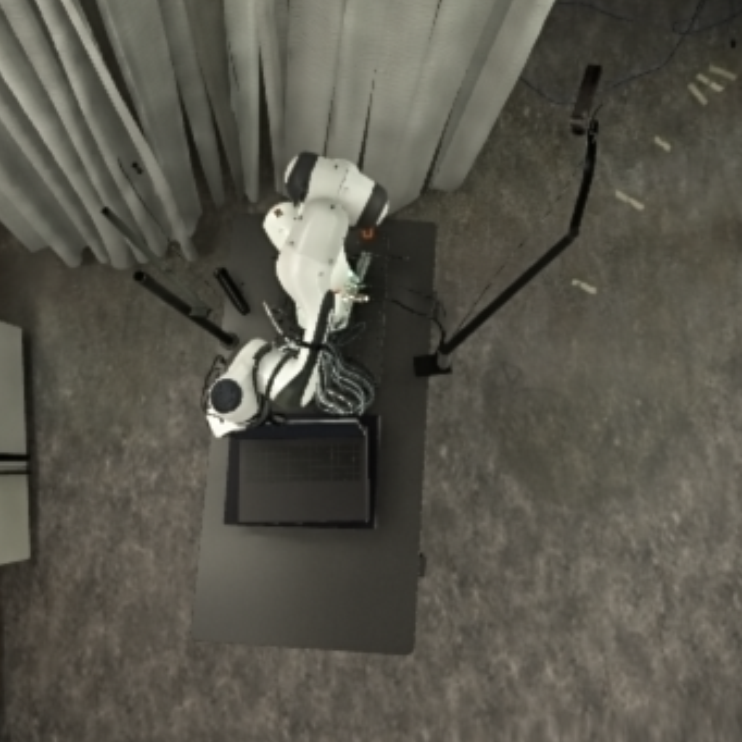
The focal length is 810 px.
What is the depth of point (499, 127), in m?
3.24
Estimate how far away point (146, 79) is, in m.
2.09
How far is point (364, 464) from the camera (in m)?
2.10
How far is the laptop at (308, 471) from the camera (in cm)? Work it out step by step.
Real size ≈ 34.1 cm
Opposite edges: (237, 473), (367, 470)
Size in pixels = √((367 − 237)² + (473 − 470)²) = 130 px
Distance from the camera = focal length × real size ÷ size in pixels = 810 × 34.1 ÷ 130 = 212.5 cm
